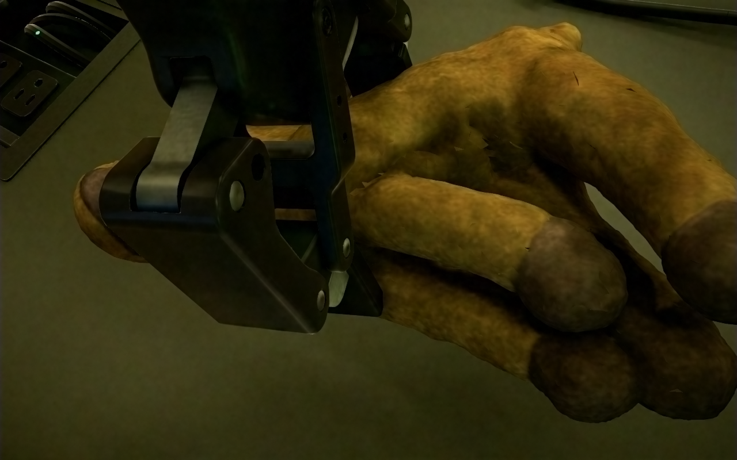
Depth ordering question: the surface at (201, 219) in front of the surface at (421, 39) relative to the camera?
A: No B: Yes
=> B
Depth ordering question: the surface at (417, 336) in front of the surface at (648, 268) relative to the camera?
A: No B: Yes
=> A
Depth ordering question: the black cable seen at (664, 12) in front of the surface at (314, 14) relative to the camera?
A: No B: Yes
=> A
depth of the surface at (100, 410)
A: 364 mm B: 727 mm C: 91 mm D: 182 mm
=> A
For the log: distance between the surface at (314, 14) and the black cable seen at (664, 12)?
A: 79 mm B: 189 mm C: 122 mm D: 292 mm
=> D
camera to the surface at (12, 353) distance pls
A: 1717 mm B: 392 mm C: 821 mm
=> B
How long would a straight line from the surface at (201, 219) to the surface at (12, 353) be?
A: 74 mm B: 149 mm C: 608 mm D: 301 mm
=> D
